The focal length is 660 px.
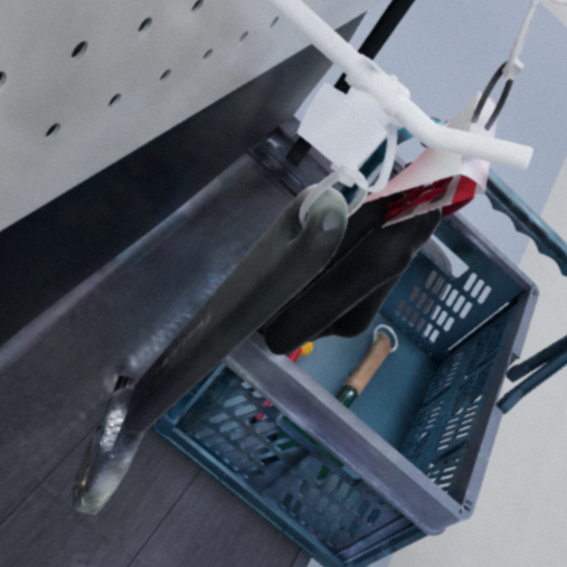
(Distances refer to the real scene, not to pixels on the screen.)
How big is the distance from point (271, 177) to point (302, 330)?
0.44 meters

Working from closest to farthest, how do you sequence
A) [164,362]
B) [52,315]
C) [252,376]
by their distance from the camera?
1. [164,362]
2. [252,376]
3. [52,315]

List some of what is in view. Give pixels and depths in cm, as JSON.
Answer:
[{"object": "blue basket", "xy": [352, 538], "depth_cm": 47.5}, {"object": "hand trowel", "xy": [380, 345], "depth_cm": 65.1}, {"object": "adjustable wrench", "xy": [292, 261], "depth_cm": 13.7}]

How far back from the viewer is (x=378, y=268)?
0.32 m

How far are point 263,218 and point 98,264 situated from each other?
0.688 ft

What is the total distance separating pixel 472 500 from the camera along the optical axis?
0.41 meters

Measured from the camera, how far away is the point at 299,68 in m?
0.70

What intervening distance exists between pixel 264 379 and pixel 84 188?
0.527 ft

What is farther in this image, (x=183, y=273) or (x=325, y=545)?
(x=183, y=273)

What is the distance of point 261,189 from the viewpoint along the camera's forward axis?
2.436 feet

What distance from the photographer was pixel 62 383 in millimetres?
494

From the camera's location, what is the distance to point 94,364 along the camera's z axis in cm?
51.6

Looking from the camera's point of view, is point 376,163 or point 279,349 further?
point 376,163

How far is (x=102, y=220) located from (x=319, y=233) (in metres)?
0.39

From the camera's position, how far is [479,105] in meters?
0.29

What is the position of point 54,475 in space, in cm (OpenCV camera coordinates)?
(-15.6, 13.2, 45.0)

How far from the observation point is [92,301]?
0.55 meters

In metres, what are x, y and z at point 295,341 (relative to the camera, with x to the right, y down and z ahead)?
(0.007, 0.032, 0.353)
